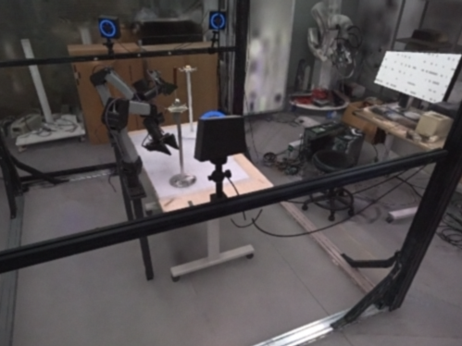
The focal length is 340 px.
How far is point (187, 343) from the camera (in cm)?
174.2
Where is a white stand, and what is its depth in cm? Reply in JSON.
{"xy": [188, 129], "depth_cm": 231.2}
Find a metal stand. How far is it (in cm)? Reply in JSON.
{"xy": [187, 178], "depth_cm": 178.7}
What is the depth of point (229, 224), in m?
2.533
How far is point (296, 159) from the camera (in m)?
3.370
